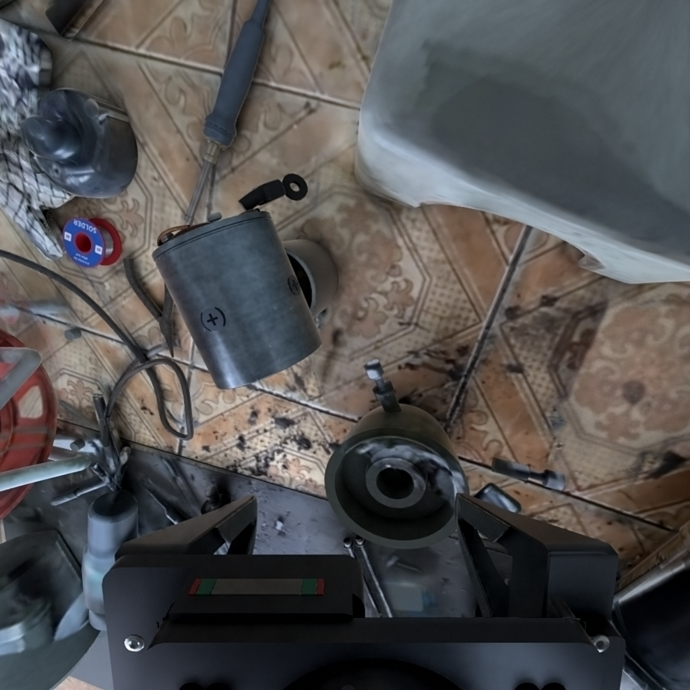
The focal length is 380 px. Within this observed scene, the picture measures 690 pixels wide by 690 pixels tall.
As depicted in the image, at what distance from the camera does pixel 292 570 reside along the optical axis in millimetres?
102

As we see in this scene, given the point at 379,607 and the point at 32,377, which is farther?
the point at 379,607

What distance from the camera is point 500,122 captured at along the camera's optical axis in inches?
7.43

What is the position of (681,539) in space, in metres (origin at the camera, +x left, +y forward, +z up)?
(-0.309, 0.351, -0.179)

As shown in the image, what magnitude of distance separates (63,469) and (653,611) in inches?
24.38

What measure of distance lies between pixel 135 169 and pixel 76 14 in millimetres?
132

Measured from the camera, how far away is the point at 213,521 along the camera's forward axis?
0.450ft

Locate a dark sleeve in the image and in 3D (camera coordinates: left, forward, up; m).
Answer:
(306, 254), at (0.032, 0.323, 0.077)

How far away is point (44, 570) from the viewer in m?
0.518

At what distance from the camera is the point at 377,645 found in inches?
3.29

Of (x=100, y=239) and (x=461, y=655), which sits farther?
(x=100, y=239)

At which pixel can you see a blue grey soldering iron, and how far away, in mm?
[232,106], 341 mm

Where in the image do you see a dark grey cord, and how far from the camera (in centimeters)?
(8,256), 38.5 centimeters

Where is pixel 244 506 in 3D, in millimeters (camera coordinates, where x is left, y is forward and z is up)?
(42, 159, -67)

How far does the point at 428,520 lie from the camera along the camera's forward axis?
37.2 cm

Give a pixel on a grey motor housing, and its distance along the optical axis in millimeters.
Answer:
[263, 308], 242 millimeters

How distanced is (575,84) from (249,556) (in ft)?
0.773

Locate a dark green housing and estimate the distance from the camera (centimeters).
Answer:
(392,482), 38.7 centimeters

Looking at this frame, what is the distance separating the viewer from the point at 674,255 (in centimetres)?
20.3

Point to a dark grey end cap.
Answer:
(59, 125)

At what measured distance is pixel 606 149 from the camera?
0.599 feet

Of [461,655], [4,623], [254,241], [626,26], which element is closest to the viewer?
[461,655]

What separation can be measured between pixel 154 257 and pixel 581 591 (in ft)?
0.871
